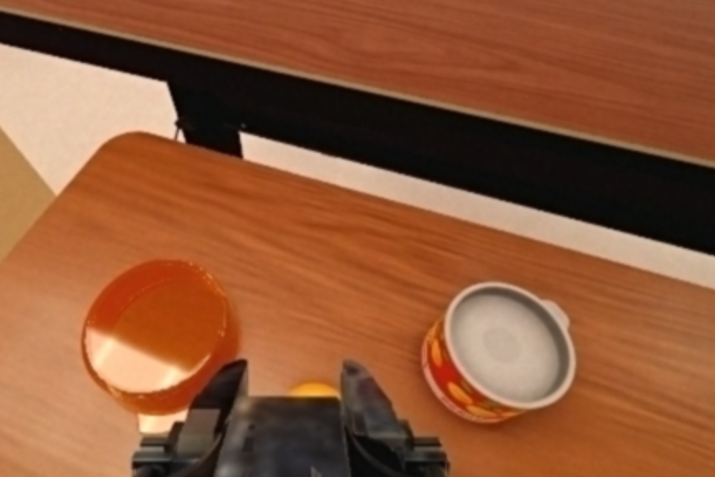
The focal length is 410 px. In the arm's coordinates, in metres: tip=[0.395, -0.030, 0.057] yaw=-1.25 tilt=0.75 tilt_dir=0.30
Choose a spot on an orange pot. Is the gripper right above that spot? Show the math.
Orange pot: pixel (164, 340)
Where the gripper would land: (294, 408)
Offset right in the image ≈ -0.071 m
Offset up in the image ≈ 0.032 m
Image right, in the arm's axes = (cos(yaw), sin(yaw)) = (cos(-1.25), sin(-1.25)) = (0.315, -0.949)
Image up, in the arm's axes = (-sin(yaw), cos(yaw)) = (0.949, 0.315)
Move = offset right * image right + offset up * image up = -0.071 * (0.315, -0.949) + 0.032 * (0.949, 0.315) = (0.008, 0.077) m
New position = tip + move = (0.395, -0.030) + (0.008, 0.077) = (0.403, 0.047) m
Distance to move = sqrt(0.008^2 + 0.077^2) = 0.077 m
Lined up (within 0.02 m)? 0.077 >= 0.02, so no
